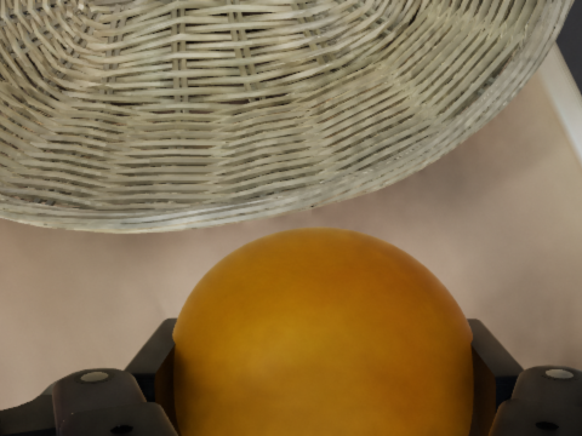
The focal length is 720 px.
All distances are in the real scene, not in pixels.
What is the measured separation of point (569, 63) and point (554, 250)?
3.553 feet

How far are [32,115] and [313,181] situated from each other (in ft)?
0.333

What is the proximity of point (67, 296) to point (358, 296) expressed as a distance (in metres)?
0.179

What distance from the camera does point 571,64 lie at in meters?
1.236

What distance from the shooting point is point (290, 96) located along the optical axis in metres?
0.252

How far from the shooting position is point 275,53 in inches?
9.97

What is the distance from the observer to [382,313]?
0.118 m

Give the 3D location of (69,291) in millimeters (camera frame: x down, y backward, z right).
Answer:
(27, -269, -83)

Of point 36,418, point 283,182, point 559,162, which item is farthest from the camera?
point 559,162

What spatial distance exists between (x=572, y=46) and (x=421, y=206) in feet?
3.625

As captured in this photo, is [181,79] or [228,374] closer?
[228,374]

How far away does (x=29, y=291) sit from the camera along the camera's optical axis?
0.885ft

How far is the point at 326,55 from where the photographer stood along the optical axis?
0.830ft

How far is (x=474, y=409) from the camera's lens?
126mm

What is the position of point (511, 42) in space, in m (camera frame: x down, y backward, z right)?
(-0.052, -0.209, 0.065)

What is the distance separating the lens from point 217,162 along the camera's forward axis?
23.1 centimetres

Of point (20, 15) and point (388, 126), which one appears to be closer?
point (388, 126)
